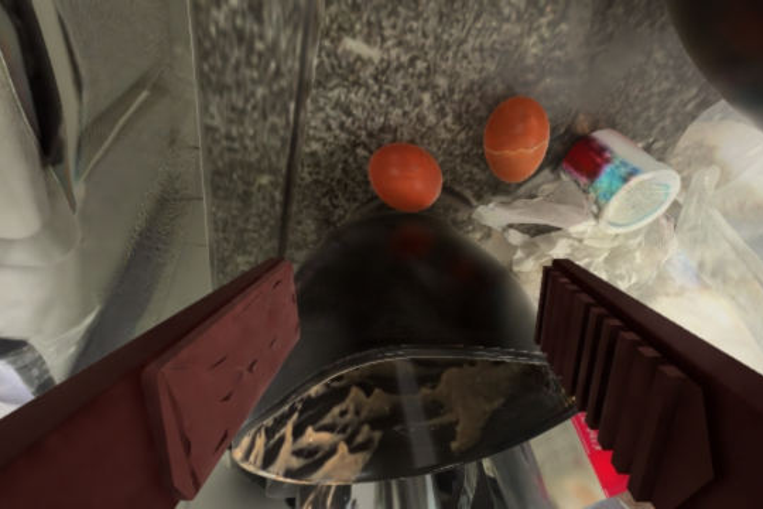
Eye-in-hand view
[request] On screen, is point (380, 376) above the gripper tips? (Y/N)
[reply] N.
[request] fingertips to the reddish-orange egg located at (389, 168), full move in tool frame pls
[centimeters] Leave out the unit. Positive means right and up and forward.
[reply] (-1.9, 2.7, 14.0)
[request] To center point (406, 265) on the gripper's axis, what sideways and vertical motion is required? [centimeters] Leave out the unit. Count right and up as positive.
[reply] (-0.6, -2.2)
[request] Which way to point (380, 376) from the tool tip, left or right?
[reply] left
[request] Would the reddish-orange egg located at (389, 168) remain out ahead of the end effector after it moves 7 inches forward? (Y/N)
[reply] N.
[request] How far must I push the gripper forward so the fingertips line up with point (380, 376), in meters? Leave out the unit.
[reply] 0.207
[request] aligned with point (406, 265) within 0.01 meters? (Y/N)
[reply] N.
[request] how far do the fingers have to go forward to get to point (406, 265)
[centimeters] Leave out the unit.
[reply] 9.2
